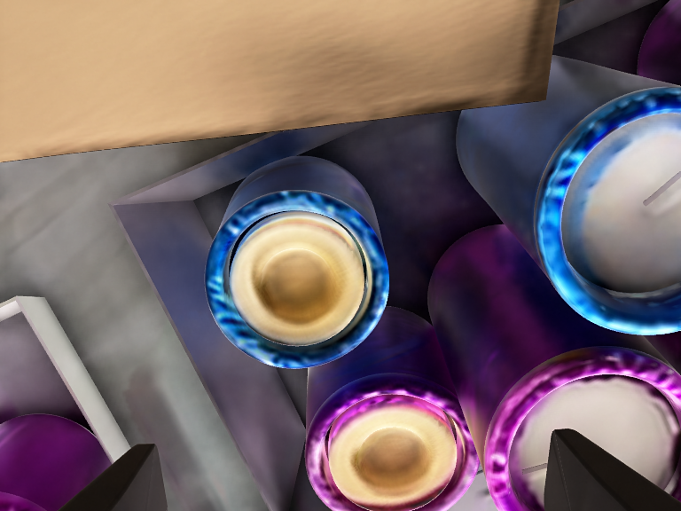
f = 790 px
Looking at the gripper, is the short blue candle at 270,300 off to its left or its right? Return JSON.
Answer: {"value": "left"}
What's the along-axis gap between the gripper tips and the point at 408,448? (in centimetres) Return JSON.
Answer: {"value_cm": 9.7}
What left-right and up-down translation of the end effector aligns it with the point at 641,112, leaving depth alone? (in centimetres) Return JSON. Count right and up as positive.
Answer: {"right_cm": 5.7, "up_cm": 3.3}
